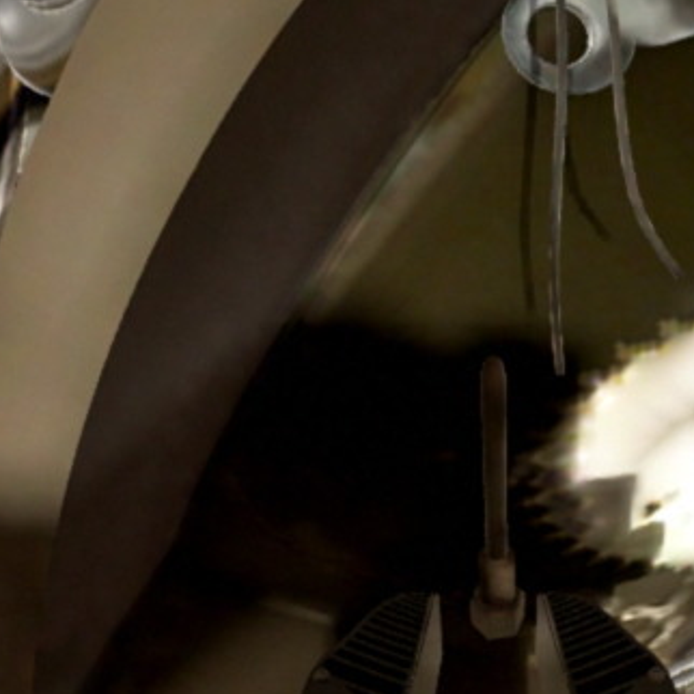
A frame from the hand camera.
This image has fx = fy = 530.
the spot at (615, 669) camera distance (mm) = 88
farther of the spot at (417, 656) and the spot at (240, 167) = spot at (417, 656)
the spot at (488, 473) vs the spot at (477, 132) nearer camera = spot at (477, 132)
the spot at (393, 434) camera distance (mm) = 118
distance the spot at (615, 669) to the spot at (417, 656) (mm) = 45
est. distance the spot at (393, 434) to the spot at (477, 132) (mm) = 67
